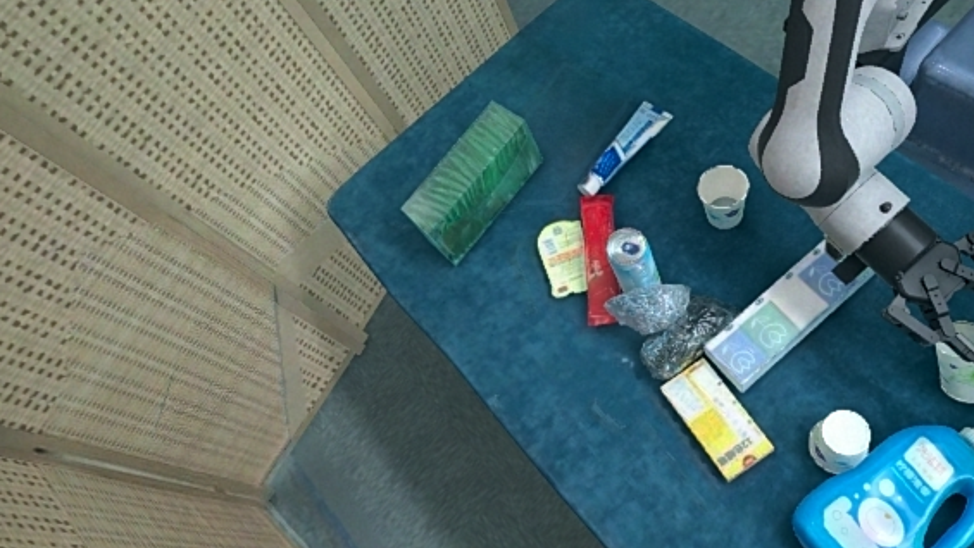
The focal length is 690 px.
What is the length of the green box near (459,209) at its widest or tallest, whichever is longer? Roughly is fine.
0.24 metres or so.
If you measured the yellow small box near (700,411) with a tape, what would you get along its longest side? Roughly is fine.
Looks like 0.15 metres.
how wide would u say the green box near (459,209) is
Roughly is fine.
It's about 0.13 metres across.
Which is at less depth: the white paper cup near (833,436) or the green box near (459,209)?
That would be the white paper cup.
